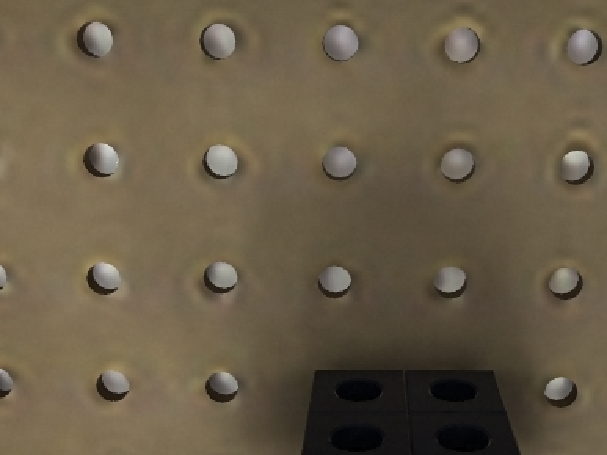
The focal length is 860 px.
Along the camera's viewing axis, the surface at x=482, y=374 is 7.3 in out.
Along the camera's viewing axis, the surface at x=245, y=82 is 7.1 in out.
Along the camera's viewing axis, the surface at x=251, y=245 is 7.4 in out.
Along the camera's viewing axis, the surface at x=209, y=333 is 7.7 in out.
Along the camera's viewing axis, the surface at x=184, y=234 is 7.4 in out.
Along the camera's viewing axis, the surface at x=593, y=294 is 7.3 in out.
